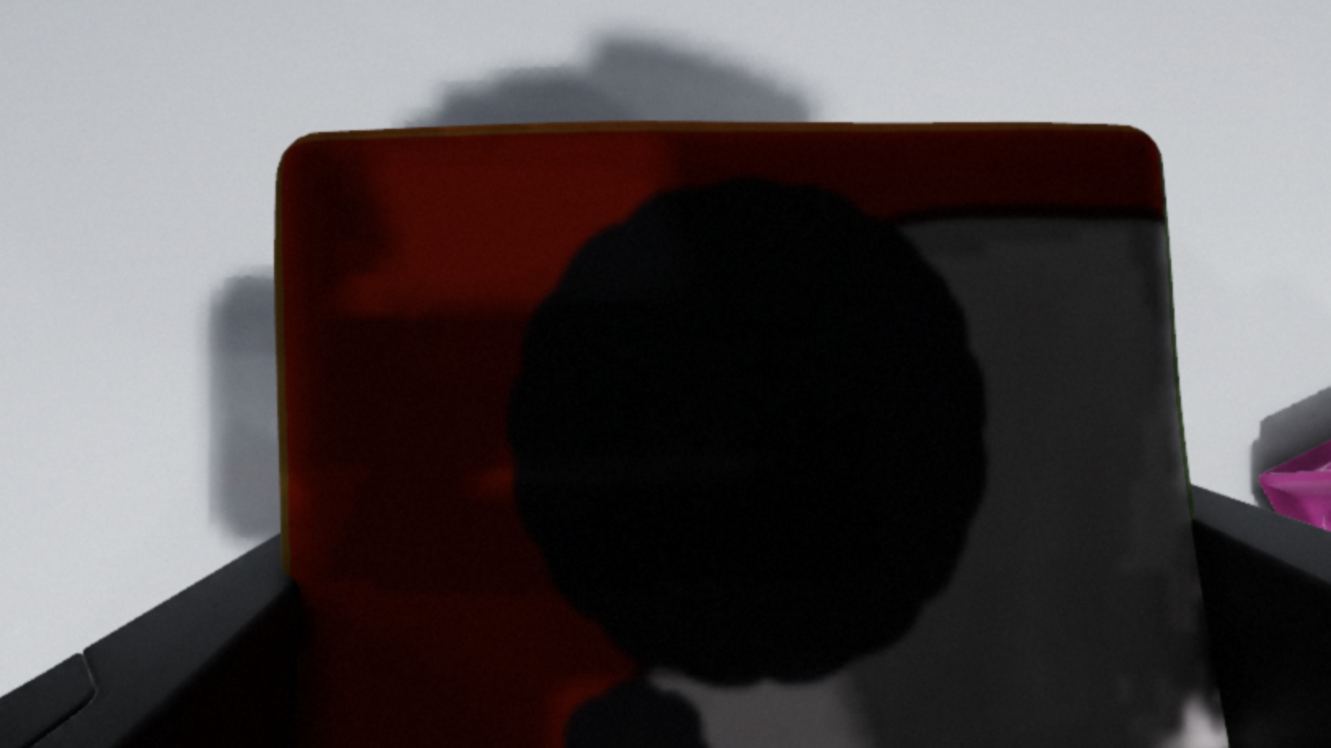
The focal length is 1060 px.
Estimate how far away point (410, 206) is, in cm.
8.6
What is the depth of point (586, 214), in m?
0.086
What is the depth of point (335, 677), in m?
0.083
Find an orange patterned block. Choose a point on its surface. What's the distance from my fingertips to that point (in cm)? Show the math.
Where the fingertips would meet: at (711, 534), depth ≈ 10.9 cm
Orange patterned block: at (623, 476), depth ≈ 8.4 cm
Forward = object depth - fingertip depth = 8.4 - 10.9 = -2.5 cm
Right of the fingertips ≈ -0.9 cm
Down from the fingertips ≈ -0.9 cm
Straight-line distance = √(forward² + right² + down²) = √((-2.5)² + (-0.9)² + (-0.9)²) = 2.8 cm
